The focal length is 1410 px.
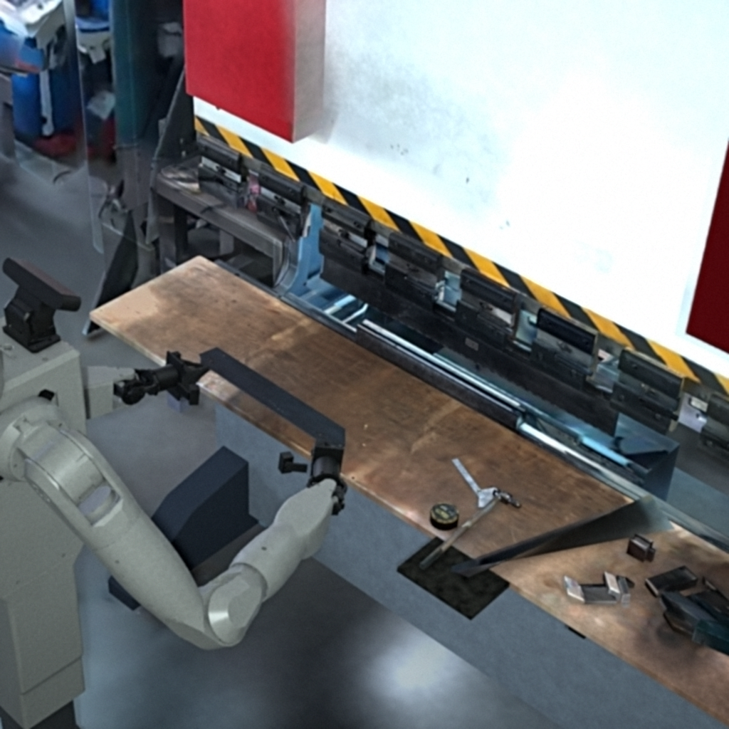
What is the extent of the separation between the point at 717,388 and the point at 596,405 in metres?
0.322

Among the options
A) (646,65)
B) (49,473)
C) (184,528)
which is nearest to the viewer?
(49,473)

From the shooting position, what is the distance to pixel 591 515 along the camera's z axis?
312.2 centimetres

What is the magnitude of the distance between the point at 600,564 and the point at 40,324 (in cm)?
129.3

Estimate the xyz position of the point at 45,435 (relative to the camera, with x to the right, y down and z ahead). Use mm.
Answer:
(-548, 122, 2415)

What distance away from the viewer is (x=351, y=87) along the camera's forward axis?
10.676ft

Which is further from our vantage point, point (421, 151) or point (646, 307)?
point (421, 151)

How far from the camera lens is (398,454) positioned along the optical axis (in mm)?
3255

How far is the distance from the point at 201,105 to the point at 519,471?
127.6 centimetres

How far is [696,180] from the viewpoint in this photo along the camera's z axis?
8.943ft

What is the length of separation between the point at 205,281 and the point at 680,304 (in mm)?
1407

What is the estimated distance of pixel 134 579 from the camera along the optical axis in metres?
2.473

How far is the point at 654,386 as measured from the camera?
9.844 feet

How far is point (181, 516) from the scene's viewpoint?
408.9 cm

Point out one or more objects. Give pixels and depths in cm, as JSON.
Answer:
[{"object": "grey hammer", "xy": [500, 495], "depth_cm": 312.9}, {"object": "metal bracket", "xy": [609, 591], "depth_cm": 291.4}, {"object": "teal angular block", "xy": [706, 629], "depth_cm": 281.0}]

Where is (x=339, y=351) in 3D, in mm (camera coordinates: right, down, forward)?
(-64, -33, 3564)

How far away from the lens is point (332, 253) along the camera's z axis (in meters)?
3.511

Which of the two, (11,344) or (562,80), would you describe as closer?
(11,344)
